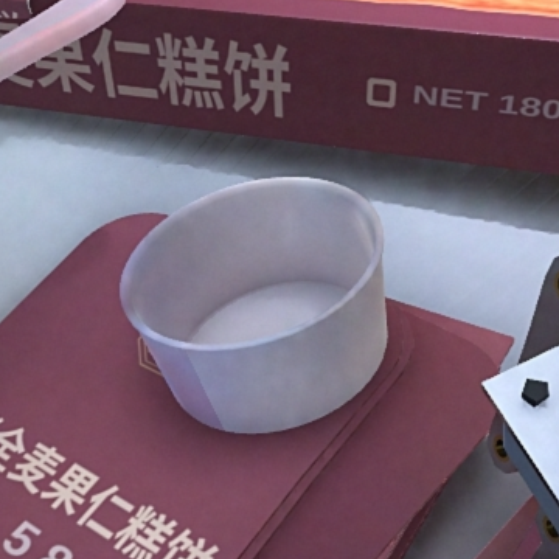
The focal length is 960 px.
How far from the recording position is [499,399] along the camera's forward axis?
140 mm

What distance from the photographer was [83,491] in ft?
1.070

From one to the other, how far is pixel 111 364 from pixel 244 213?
3.07 inches

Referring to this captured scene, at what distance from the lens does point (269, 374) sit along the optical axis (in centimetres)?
30.4

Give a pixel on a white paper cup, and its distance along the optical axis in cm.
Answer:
[270, 348], 29.5 cm

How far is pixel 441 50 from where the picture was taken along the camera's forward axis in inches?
15.55

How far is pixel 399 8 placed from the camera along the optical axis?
0.402m

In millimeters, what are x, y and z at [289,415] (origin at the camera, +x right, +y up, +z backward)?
(3, -46, -323)

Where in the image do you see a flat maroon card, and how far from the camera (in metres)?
(434,434), 0.324 metres

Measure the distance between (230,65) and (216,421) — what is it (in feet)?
0.564

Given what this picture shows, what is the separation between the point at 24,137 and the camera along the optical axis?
48.0cm

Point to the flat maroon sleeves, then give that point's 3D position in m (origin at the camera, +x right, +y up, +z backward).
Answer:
(101, 541), at (-0.059, -0.086, -0.311)

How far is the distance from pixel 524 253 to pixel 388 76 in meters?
0.095

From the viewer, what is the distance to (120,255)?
16.15 inches

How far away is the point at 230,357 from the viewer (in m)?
0.296

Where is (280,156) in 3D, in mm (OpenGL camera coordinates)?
(0, 58, -463)

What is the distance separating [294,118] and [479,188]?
9.0cm
